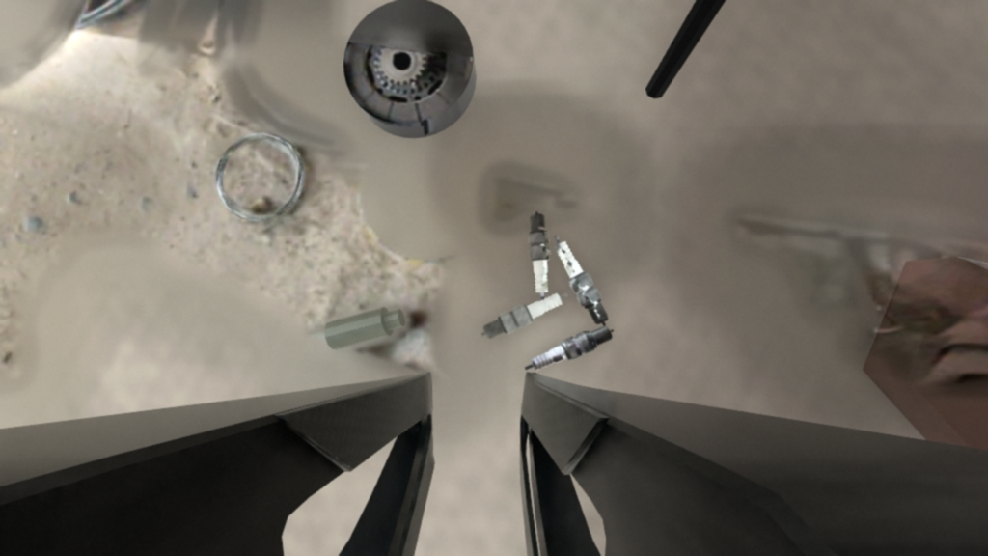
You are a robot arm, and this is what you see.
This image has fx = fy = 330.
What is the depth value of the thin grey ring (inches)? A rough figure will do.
12

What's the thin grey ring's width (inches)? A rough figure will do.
3

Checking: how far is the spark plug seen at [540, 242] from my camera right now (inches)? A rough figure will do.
11

